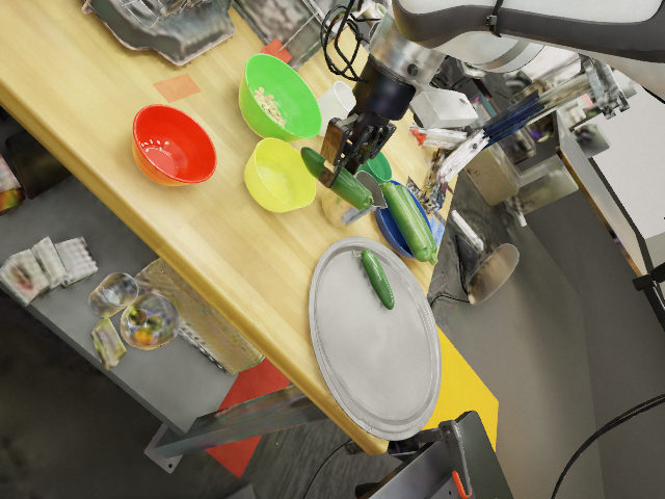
The camera is separated from the yellow bowl at (274,173) by 75.1 cm.
From the camera's viewpoint, the closer of the surface at (108,350) and the surface at (638,4) is the surface at (638,4).
The green pepper at (353,194) appears at a camera distance of 63.2 cm.
The red bowl at (180,162) lies at roughly 61.1 cm from the camera.
The direct distance between the grey tray at (358,371) and the yellow bowl at (274,173) works out to 34.4 cm.
